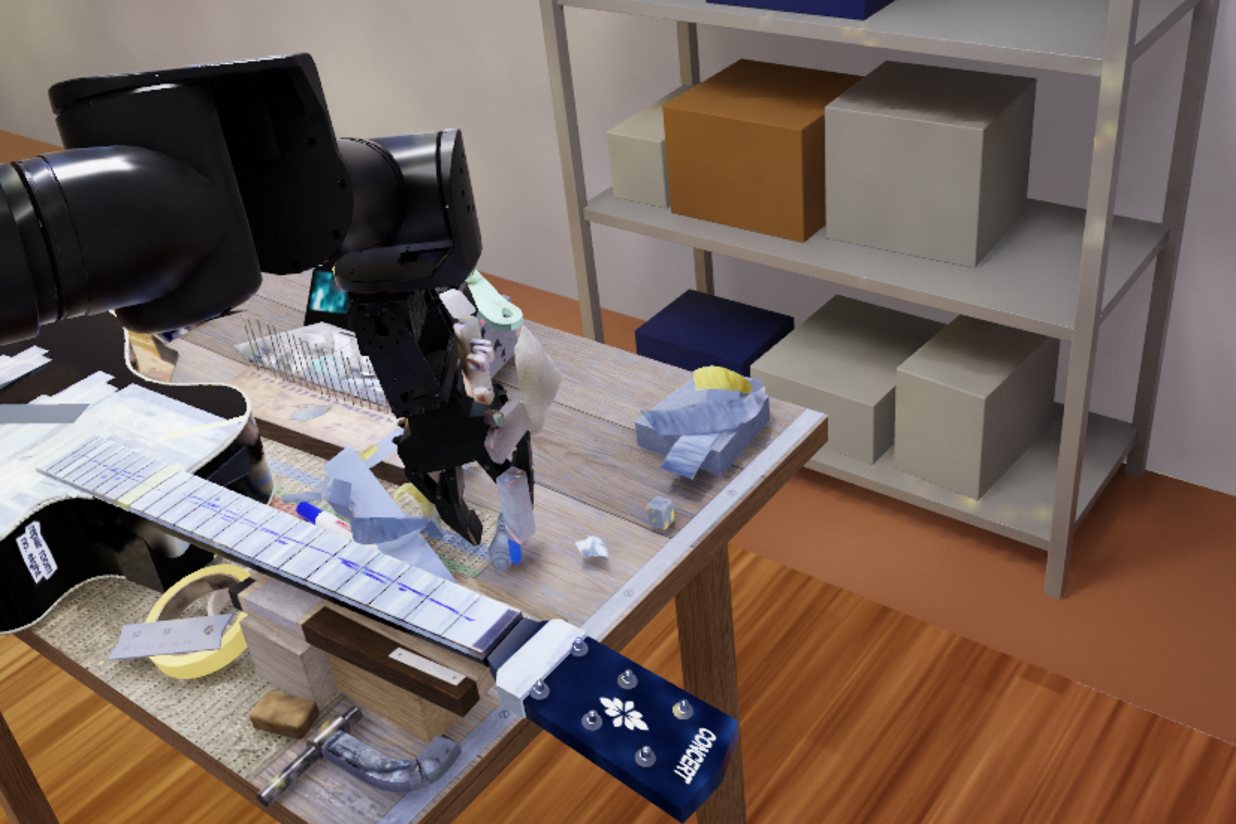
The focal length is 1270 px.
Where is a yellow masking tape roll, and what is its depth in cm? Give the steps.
Position in the image: (221, 579)
Endpoints: (148, 615), (237, 566)
Size in the image = √((237 - 148)² + (615 - 566)²) = 102 px
Actual size ≈ 7.9 cm
Depth = focal length · actual size / size in the image = 1270 · 7.9 / 102 = 98.4 cm
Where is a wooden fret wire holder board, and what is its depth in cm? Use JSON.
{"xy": [323, 437], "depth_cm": 120.3}
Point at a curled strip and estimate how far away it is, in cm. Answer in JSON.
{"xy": [733, 416], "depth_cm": 114.2}
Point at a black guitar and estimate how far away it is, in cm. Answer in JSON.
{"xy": [183, 494], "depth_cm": 101.2}
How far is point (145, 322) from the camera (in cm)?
63.2
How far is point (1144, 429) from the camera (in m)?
2.392
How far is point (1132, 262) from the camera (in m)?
2.086
